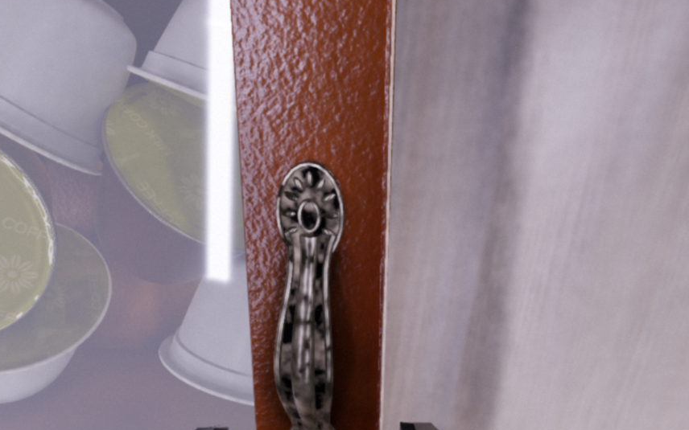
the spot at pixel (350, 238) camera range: 9.9 cm.
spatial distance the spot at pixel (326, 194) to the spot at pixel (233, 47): 2.5 cm.
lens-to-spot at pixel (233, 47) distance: 9.0 cm.
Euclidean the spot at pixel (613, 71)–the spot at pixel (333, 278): 12.1 cm.
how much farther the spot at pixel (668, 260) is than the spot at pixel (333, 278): 10.3 cm.
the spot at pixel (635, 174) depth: 19.3 cm.
